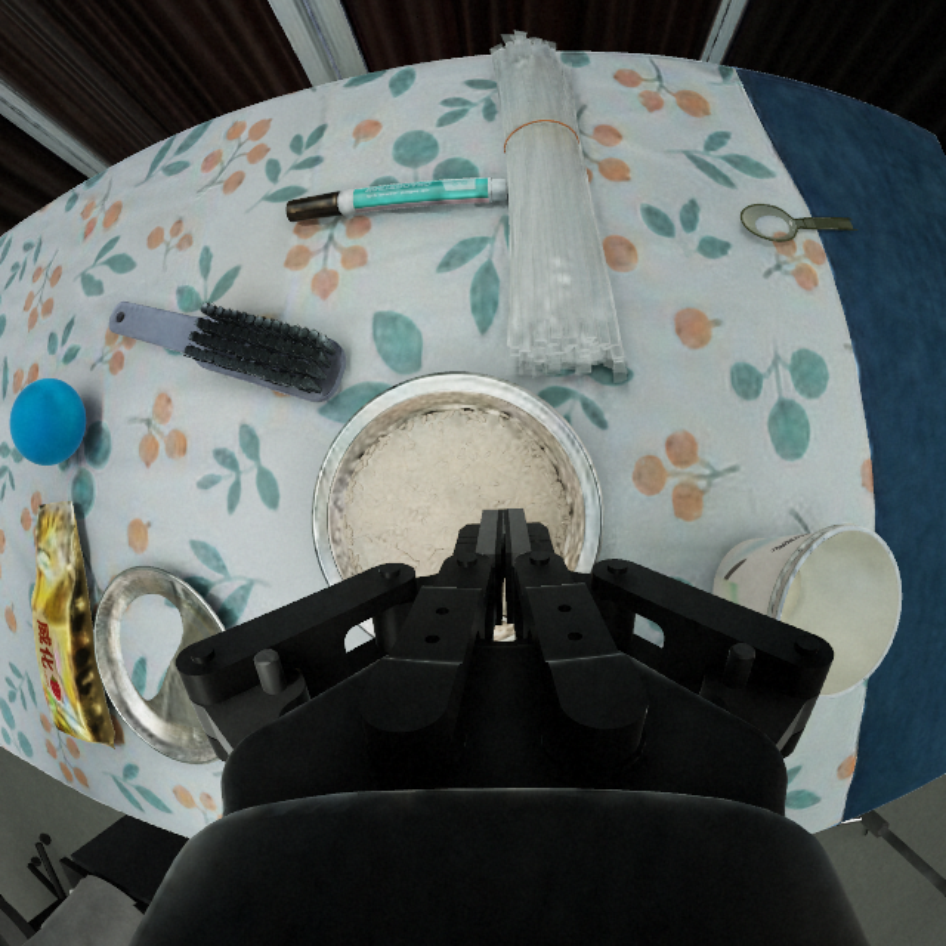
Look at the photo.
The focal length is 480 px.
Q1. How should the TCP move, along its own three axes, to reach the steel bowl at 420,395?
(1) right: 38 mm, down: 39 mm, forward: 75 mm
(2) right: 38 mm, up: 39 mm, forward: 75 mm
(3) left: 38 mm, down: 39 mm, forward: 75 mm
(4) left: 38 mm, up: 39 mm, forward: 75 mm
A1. (4) left: 38 mm, up: 39 mm, forward: 75 mm

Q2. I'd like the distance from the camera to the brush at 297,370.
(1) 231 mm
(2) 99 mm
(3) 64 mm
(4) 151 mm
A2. (1) 231 mm

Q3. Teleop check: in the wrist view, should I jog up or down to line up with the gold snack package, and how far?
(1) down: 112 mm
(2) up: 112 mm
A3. (1) down: 112 mm

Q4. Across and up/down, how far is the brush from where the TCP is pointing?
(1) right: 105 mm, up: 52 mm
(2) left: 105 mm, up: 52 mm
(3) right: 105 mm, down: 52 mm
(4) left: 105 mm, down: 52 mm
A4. (2) left: 105 mm, up: 52 mm

